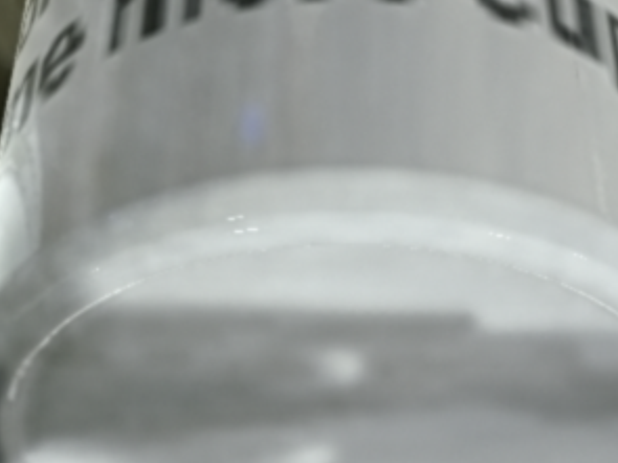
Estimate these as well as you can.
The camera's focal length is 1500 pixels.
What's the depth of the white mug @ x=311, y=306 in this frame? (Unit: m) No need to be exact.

I'd estimate 0.14 m.

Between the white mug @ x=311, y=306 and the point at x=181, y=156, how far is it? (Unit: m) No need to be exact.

Around 0.02 m.

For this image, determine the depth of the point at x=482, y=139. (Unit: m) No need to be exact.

It's 0.13 m away.

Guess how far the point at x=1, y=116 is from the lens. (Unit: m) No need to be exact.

0.28 m.

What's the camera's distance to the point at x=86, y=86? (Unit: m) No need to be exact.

0.15 m.

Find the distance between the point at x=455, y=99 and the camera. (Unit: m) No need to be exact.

About 0.14 m from the camera.

